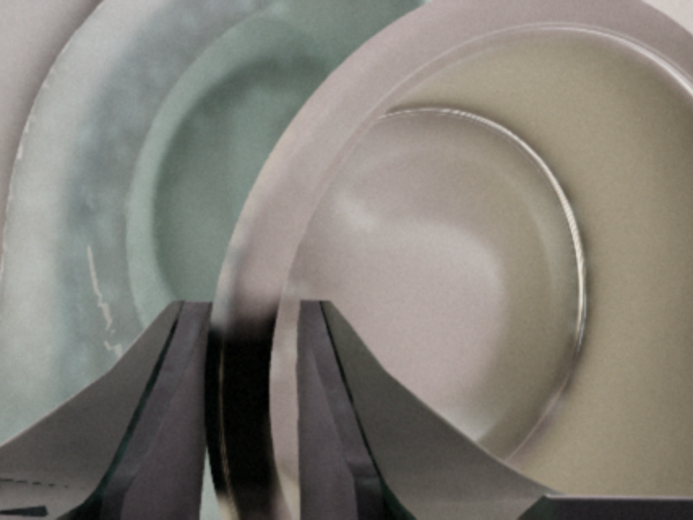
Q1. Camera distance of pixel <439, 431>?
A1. About 89 millimeters.

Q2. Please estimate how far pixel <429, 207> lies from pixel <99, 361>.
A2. About 85 millimeters.

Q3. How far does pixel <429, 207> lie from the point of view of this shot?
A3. About 191 millimeters.

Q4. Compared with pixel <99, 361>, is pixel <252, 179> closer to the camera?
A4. No.

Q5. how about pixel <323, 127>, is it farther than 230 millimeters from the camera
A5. No.

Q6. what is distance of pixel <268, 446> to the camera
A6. About 132 millimeters.

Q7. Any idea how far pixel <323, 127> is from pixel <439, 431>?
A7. About 57 millimeters.

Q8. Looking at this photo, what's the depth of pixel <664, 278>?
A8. About 200 millimeters.

